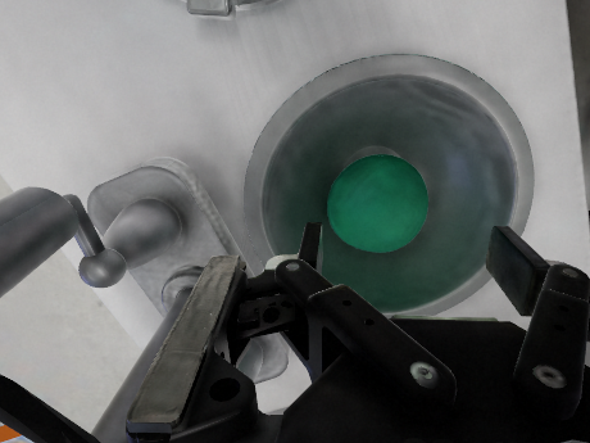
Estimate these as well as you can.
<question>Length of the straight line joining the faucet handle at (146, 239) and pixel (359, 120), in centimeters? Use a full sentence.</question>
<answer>Measured point to point, the faucet handle at (146, 239) and pixel (359, 120) are 14.5 centimeters apart.</answer>
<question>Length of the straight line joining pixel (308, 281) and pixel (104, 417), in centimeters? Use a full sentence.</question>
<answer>Measured point to point, pixel (308, 281) and pixel (104, 417) are 9.1 centimeters apart.</answer>
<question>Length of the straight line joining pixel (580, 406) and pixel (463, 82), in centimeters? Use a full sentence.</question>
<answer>Measured point to point, pixel (580, 406) and pixel (463, 82) are 14.8 centimeters apart.</answer>
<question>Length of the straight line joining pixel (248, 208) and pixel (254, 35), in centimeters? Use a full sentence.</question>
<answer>Measured point to point, pixel (248, 208) and pixel (254, 35) are 8.9 centimeters apart.</answer>
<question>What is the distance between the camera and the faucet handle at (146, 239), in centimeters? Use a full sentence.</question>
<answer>In camera coordinates, the faucet handle at (146, 239) has a depth of 17.2 centimeters.</answer>
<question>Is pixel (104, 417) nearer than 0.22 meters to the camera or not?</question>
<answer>yes</answer>
